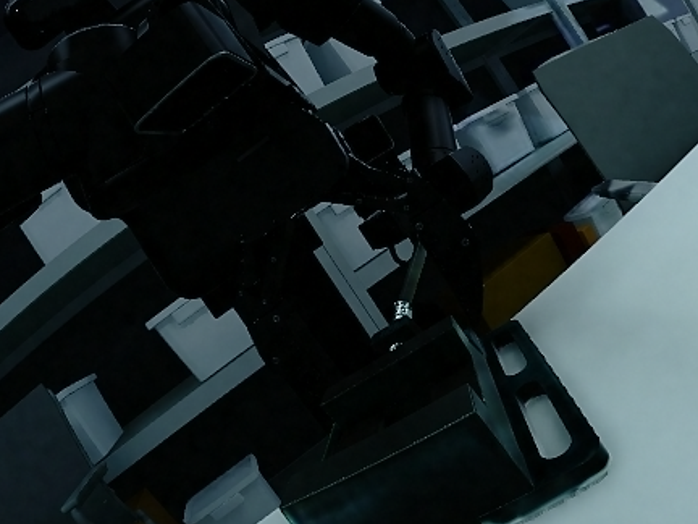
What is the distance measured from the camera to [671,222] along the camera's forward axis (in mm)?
263

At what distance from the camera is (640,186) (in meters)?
0.567

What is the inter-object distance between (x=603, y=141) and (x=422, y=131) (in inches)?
15.51

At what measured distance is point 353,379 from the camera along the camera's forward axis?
0.231 meters

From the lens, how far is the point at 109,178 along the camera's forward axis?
25.7cm

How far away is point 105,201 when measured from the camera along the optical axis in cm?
27.0

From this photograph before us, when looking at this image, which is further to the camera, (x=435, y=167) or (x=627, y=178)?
(x=627, y=178)

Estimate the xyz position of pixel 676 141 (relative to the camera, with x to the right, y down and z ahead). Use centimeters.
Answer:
(66.0, -26.8, 76.2)

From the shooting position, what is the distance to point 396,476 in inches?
5.32

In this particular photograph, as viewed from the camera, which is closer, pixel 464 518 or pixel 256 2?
pixel 464 518

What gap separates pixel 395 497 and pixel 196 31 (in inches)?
6.85

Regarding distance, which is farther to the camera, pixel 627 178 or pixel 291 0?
pixel 627 178

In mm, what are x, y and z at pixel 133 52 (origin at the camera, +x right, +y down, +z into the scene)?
(-82, -79, 150)

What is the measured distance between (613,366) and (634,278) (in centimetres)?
8.4

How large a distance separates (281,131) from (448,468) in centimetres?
18.7

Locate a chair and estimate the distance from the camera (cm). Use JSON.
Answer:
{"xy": [21, 503], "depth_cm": 87.4}

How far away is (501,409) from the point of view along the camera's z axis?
7.02 inches

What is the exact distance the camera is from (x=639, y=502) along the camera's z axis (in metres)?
0.104

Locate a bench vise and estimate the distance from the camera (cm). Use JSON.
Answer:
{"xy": [449, 424], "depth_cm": 13.0}
